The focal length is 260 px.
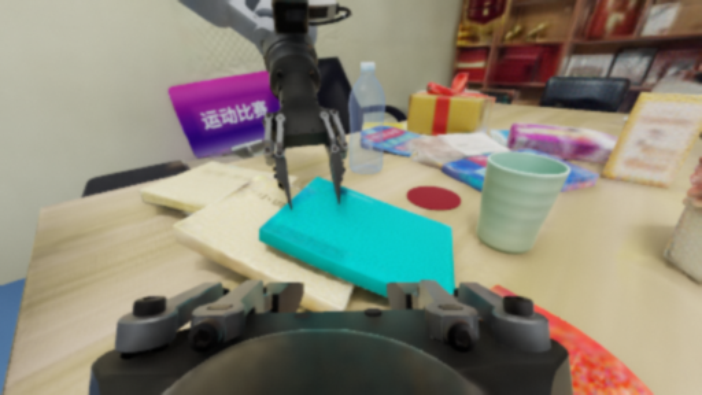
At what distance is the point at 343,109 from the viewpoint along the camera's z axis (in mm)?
1814

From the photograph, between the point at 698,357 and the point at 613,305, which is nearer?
the point at 698,357

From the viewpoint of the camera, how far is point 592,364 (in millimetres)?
168

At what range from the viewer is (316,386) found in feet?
0.060

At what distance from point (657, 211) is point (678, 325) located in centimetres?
27.4

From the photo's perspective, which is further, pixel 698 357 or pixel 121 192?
pixel 121 192

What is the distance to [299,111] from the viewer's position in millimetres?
321

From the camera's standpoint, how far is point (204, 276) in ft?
0.967

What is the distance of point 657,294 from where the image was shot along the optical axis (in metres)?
0.265

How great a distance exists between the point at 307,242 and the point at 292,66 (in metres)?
0.224

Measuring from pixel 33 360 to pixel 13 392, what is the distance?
0.026 m

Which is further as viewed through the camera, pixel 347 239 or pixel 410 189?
pixel 410 189

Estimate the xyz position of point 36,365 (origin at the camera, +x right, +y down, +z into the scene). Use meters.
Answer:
(-0.250, 0.133, 0.208)

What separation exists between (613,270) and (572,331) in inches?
6.85

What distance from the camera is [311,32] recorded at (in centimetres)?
39.1

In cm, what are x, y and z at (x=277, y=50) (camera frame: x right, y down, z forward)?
(-9.7, -19.4, 34.6)

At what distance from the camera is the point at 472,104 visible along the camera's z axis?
2.321 feet
